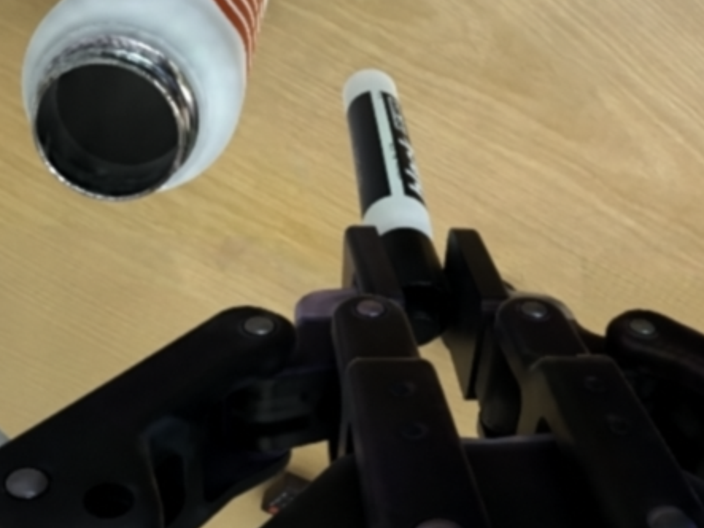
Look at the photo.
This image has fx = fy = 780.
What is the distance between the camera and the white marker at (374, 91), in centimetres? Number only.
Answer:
23.9
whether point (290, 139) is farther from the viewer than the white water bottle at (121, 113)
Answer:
Yes
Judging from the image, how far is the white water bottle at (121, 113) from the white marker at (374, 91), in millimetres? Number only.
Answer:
167
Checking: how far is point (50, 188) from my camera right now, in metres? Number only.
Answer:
0.537
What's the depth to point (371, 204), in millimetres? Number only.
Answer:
191
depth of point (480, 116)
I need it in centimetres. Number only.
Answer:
51.4
